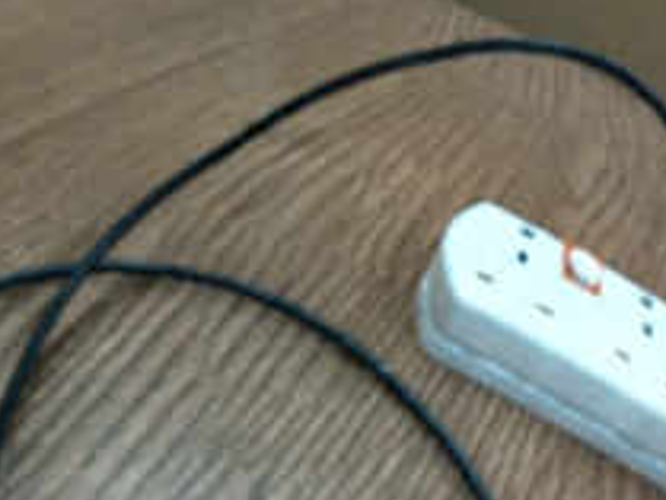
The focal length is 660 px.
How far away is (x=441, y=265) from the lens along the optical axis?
21.4 centimetres

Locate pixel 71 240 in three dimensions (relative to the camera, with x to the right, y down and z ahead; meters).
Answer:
(-0.088, -0.005, 0.210)

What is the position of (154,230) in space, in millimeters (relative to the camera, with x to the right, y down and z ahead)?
(-62, -7, 225)

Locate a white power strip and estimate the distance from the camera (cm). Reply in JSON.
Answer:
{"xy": [530, 342], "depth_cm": 19.8}

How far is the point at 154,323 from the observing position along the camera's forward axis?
0.631ft

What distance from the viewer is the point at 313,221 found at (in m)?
0.254

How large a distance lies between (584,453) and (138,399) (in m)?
0.147

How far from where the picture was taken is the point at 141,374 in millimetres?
176

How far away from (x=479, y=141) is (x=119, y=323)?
236 mm

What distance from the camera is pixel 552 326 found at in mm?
201

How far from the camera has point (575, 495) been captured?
0.192m

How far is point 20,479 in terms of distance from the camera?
0.460 ft

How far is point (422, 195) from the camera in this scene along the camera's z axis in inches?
11.52

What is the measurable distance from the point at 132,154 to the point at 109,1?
0.187 meters
